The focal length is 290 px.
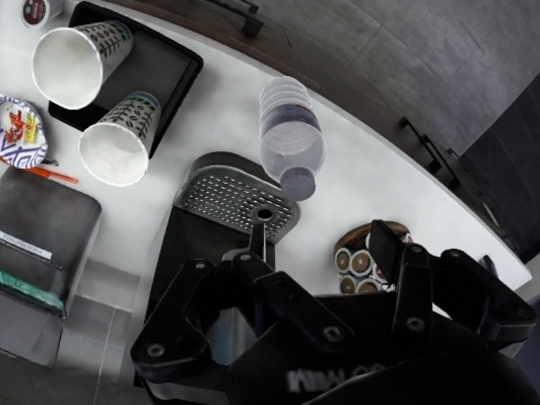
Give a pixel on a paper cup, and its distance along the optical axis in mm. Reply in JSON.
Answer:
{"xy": [131, 139], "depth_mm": 364}

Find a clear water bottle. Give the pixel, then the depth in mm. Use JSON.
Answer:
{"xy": [295, 130], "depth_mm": 240}

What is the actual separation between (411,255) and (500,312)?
49mm

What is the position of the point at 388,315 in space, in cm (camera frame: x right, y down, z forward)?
(3.9, 3.6, 8.4)

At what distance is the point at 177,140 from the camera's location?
1.354 ft

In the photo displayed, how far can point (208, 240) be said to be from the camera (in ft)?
1.49

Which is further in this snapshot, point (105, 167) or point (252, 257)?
point (105, 167)

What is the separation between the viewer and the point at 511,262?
727 mm

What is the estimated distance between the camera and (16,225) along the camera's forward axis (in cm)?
35.1

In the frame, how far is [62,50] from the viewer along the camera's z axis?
0.23 metres

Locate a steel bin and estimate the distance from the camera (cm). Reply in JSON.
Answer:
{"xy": [9, 231], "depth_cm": 33.7}

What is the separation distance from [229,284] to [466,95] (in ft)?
5.29

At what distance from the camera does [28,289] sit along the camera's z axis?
1.317 ft

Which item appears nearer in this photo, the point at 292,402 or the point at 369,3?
the point at 292,402

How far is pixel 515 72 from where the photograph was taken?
41.23 inches

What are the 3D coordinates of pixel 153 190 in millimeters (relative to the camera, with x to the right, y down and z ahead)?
(-206, -23, 481)

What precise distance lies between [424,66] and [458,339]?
4.619 feet

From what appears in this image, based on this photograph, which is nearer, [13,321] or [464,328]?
[464,328]

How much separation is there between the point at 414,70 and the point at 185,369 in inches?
56.33

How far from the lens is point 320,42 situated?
41.69 inches
